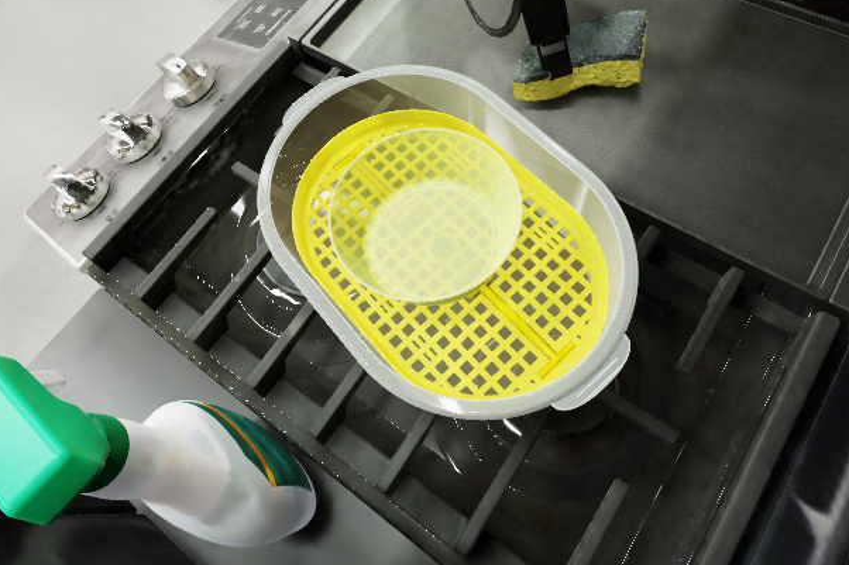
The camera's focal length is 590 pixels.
**Looking at the yellow green bowl at column 418, row 234, how wide is it? (in centimeters) Roughly is fine. Answer in a sentence.**
The physical width of the yellow green bowl at column 418, row 234 comes out to 12 cm.

**Is it the yellow strainer insert at column 350, row 138 or the white spray bottle at column 260, row 495 that's closer to the camera? Answer in a sentence.**
In the comparison between the yellow strainer insert at column 350, row 138 and the white spray bottle at column 260, row 495, the closer to the camera is the white spray bottle.

**Measure the white spray bottle at column 260, row 495 to the yellow strainer insert at column 350, row 138, straight line. (in centimeters) Roughly is fine. Answer in a sentence.**
The distance of the white spray bottle at column 260, row 495 from the yellow strainer insert at column 350, row 138 is about 25 cm.

